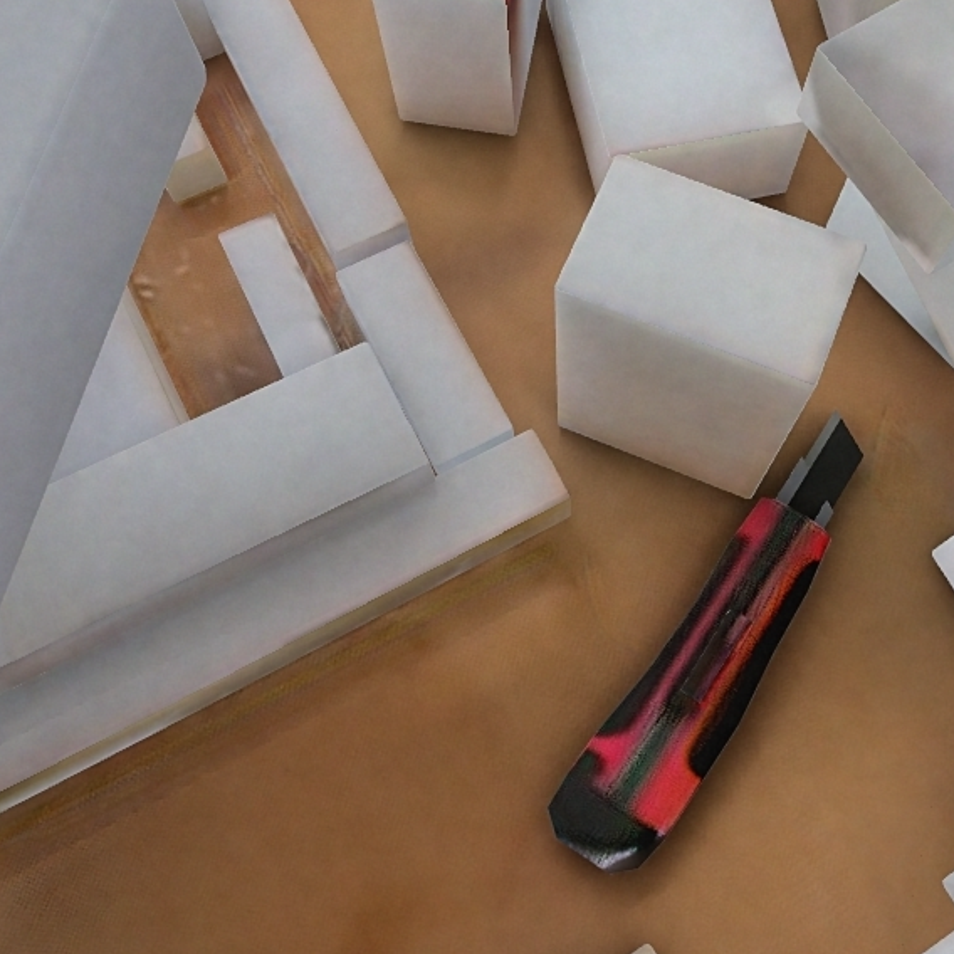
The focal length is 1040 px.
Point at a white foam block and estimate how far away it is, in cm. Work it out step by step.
Position in the image: (686, 390)
Endpoints: (559, 278), (819, 375)
Apparent size = sqrt((819 - 559)^2 + (375 - 278)^2) = 278 px
Real size ≈ 8.0 cm
Distance = focal length * real size / apparent size = 1040 * 8.0 / 278 = 29.9 cm
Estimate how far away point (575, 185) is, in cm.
44.2
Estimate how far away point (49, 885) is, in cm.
35.6
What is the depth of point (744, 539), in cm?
38.3
